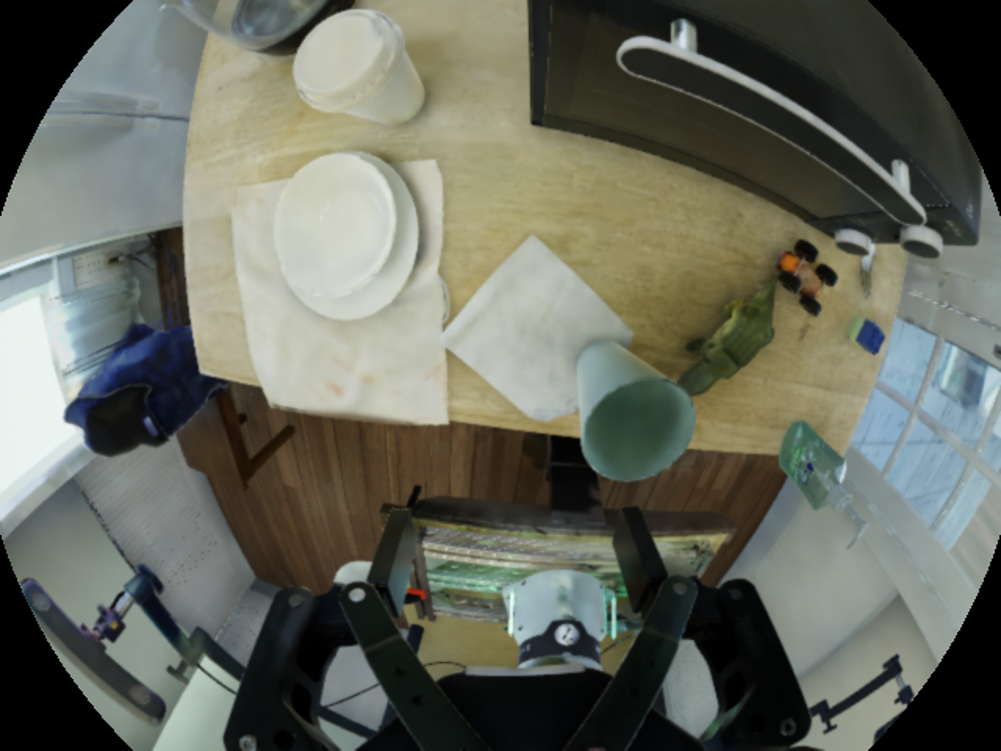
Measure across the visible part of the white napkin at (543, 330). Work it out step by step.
Actual size ≈ 14.2 cm
Edge pixels: (495, 387), (584, 282)
Size in pixels = √((584 − 495)² + (387 − 282)²) = 138 px
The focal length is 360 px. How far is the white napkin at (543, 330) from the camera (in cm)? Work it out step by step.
Distance from the camera = focal length × actual size ÷ size in pixels = 360 × 14.2 ÷ 138 = 37.0 cm
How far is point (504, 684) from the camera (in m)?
0.06
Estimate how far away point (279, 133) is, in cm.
29.1
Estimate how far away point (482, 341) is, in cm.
36.5
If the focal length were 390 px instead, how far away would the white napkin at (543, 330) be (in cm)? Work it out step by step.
Distance from the camera = focal length × actual size ÷ size in pixels = 390 × 14.2 ÷ 138 = 40.1 cm
